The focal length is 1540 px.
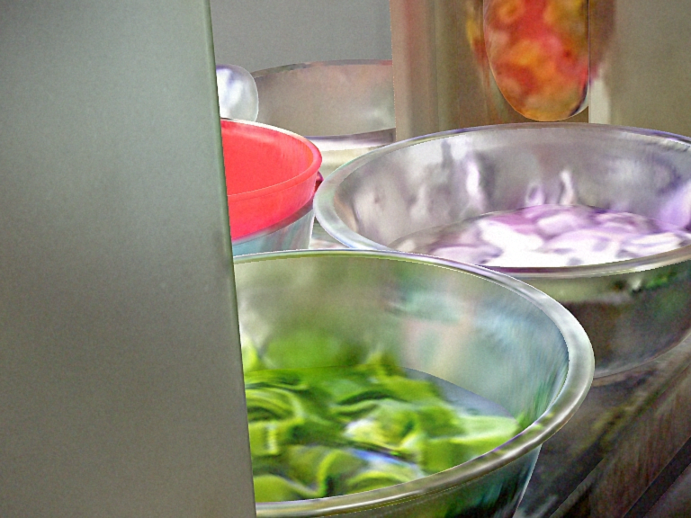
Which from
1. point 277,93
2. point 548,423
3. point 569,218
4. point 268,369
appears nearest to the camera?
point 548,423

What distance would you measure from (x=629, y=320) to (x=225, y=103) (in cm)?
42.0

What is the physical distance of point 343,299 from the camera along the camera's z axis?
680mm

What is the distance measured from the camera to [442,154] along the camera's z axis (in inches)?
33.17

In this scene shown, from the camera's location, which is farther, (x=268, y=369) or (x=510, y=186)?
(x=510, y=186)

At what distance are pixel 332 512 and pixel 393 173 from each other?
36.5cm

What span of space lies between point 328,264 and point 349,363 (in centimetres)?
4.5

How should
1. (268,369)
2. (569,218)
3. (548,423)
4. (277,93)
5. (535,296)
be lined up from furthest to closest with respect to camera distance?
(277,93), (569,218), (268,369), (535,296), (548,423)

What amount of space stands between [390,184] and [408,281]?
159 mm

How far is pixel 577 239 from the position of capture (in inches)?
31.47

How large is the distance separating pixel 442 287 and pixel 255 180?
11.62 inches

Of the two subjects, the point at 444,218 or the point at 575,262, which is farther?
the point at 444,218

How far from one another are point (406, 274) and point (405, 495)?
0.196 m

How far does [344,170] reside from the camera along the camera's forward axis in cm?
80.1

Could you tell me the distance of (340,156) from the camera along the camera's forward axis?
1.012 metres

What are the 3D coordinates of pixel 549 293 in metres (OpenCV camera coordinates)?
(0.089, 0.015, 0.675)

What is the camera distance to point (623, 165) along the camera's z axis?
834 millimetres

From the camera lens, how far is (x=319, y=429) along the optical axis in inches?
24.76

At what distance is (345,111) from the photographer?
1.193 meters

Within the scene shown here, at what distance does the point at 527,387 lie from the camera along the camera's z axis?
0.612 metres

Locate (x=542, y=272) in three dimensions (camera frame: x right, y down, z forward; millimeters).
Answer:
(84, 6, 658)

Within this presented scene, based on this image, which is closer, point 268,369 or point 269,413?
point 269,413

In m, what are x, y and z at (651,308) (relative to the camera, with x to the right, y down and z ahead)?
(0.137, 0.022, 0.690)
